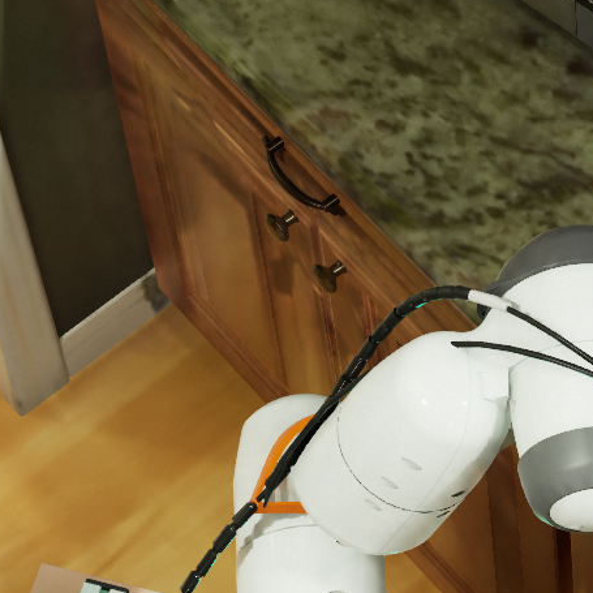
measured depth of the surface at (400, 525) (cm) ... 320
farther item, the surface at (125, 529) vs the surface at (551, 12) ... surface at (125, 529)
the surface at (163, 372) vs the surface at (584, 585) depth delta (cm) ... 76
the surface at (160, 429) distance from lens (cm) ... 473
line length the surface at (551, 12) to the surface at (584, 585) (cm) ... 52
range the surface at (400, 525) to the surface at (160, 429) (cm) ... 154
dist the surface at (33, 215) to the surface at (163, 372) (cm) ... 35
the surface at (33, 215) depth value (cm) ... 448
